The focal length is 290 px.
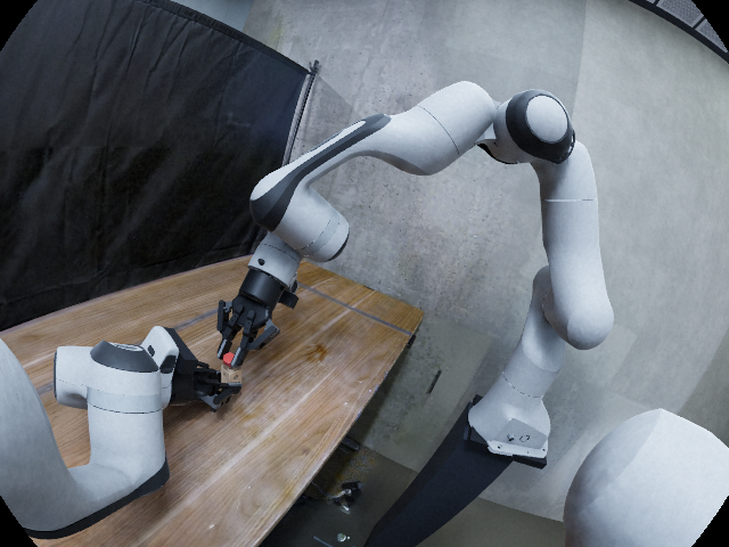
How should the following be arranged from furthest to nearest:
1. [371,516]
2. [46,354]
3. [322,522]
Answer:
[371,516] > [322,522] > [46,354]

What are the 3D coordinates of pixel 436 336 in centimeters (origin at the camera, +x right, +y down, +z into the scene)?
(28.6, 25.0, 112.0)

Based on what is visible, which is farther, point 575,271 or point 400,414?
point 400,414

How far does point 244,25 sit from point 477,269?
6.118ft

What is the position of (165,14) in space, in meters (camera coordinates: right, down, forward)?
(-0.534, -0.697, 0.434)

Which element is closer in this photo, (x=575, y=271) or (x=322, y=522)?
(x=575, y=271)

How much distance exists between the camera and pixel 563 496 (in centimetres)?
96.3

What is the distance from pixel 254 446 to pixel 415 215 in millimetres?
905

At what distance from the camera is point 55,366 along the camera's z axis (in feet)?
0.63

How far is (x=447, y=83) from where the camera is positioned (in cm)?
90.0

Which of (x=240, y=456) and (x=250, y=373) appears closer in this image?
(x=240, y=456)

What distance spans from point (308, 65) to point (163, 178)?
86.8cm

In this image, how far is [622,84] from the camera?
60.4 centimetres

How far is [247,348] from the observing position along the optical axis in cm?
47.3

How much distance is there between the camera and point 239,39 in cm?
69.2

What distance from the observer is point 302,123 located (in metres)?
1.19

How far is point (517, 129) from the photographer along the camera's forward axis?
1.090 feet

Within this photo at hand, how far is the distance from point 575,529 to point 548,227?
1.492 feet

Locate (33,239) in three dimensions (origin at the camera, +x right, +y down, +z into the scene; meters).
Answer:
(-0.781, -0.079, 0.368)

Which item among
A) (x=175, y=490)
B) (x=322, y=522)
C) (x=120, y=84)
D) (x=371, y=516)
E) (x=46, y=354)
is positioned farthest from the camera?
(x=371, y=516)

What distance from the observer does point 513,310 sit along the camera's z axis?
97.2 centimetres

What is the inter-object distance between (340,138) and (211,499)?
0.56m

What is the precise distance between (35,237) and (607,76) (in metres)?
1.78
